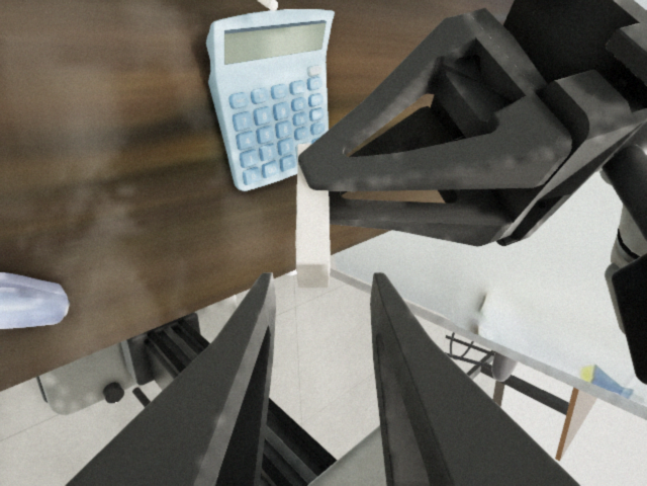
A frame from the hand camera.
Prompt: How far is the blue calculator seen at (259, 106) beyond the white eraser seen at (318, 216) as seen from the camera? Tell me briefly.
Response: That's about 23.3 cm.

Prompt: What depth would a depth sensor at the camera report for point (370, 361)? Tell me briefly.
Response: Maybe 200.2 cm.

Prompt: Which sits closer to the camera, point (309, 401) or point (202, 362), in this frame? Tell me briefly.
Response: Point (202, 362) is nearer the lens.

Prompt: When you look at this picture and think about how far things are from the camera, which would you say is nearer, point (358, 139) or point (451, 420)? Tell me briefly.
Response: Point (451, 420), I think.

